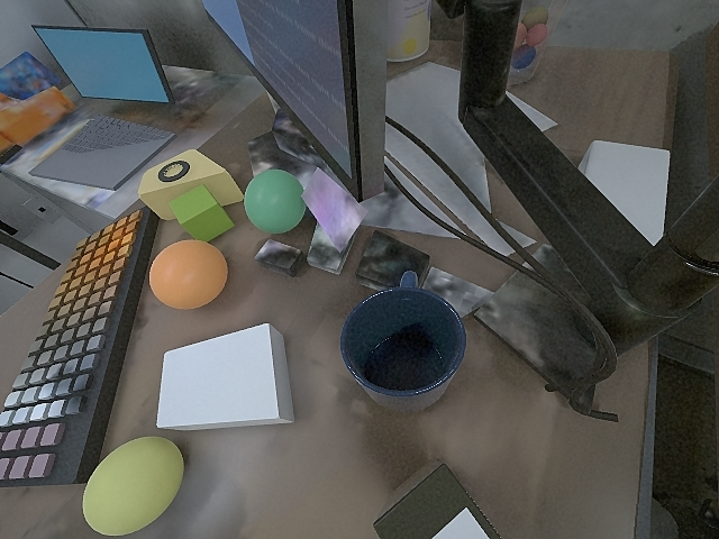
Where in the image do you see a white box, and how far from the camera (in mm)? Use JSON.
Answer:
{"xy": [261, 394], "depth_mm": 254}

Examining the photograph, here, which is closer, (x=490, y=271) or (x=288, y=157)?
(x=490, y=271)

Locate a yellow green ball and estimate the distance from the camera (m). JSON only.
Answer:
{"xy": [149, 486], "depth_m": 0.223}

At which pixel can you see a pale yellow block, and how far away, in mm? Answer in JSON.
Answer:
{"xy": [175, 176], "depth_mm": 407}

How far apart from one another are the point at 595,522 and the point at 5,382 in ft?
1.945

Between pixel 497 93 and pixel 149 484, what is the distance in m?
0.441

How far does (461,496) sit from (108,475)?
0.827 ft

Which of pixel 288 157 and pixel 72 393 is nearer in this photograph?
pixel 72 393

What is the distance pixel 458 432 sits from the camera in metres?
0.251

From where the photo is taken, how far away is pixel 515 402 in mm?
257

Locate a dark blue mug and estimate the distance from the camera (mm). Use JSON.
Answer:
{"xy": [393, 352], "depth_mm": 286}

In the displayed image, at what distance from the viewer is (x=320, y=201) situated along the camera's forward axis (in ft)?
0.998

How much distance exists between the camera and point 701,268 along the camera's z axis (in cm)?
16.3

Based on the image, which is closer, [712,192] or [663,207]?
[712,192]

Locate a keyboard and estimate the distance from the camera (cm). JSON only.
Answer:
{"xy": [44, 436], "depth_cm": 27.8}

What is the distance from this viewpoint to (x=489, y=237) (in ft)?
1.132

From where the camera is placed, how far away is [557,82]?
0.479m

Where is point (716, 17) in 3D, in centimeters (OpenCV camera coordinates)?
(51.8, -36.6, 43.3)

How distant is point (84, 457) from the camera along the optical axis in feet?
0.891

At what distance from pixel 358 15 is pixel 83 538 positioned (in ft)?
1.437

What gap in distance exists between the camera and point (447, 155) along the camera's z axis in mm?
427

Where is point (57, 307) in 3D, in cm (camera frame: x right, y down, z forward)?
(-36.6, 4.6, 36.3)
